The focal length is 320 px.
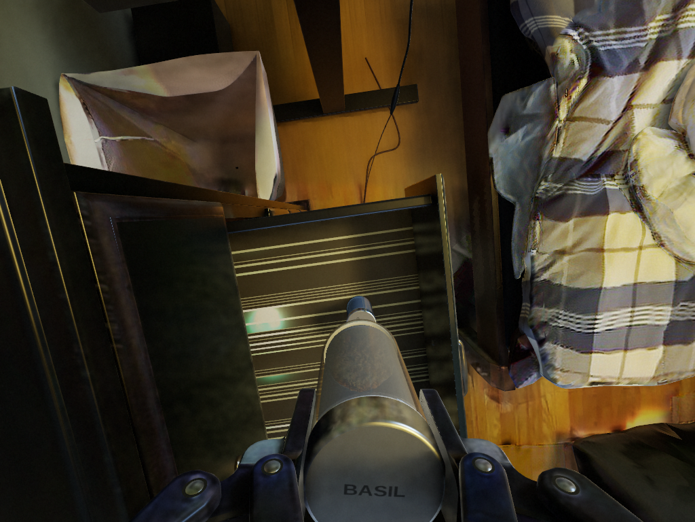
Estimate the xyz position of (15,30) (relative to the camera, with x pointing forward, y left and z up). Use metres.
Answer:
(0.668, 0.687, 0.476)

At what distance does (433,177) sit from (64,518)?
400 millimetres

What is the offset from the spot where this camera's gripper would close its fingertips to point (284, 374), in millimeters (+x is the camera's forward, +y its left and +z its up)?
(445, 122, -143)

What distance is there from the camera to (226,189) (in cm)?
127.4

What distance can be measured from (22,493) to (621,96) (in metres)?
1.017

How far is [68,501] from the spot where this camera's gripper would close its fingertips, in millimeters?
158

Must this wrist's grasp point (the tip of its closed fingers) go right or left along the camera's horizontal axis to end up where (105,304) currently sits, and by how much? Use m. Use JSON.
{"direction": "left", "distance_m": 0.142}

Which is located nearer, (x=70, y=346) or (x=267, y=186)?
(x=70, y=346)

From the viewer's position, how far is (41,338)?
0.149 metres

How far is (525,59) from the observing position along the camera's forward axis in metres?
0.875

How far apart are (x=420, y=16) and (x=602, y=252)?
106.3 cm

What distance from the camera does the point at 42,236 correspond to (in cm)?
14.4

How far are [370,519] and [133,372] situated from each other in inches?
6.35

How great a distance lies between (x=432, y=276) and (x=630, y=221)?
0.563 metres

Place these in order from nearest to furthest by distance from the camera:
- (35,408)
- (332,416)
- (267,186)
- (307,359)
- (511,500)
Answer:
(511,500)
(332,416)
(35,408)
(307,359)
(267,186)

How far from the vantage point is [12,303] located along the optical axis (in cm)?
14.4

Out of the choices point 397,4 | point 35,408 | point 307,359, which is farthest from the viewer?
point 397,4

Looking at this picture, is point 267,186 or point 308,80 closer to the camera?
point 267,186

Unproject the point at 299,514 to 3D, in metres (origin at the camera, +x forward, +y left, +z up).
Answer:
(0.073, 0.011, -0.058)

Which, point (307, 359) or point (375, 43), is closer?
point (307, 359)

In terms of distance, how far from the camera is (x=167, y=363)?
0.218 metres

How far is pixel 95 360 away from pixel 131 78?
85.5cm

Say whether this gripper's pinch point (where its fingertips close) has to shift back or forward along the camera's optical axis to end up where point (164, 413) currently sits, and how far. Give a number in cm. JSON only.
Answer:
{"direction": "forward", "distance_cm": 7.4}

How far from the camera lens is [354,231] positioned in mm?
544

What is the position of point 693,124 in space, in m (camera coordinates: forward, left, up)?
(0.622, -0.667, 0.263)

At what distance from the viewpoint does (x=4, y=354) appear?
0.147m

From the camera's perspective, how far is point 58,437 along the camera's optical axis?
0.505 ft
